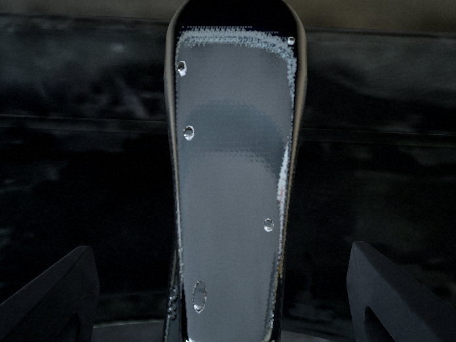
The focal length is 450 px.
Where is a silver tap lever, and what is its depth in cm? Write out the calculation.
Position in the image: (247, 76)
Edge pixels: (171, 164), (296, 164)
Apparent span = 296 - 171 = 125 px
Real span: about 3.5 cm
Depth = focal length * real span / apparent span = 450 * 3.5 / 125 = 12.6 cm
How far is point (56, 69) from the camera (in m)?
0.26
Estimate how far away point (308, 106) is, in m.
0.28
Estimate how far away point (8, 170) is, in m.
0.26
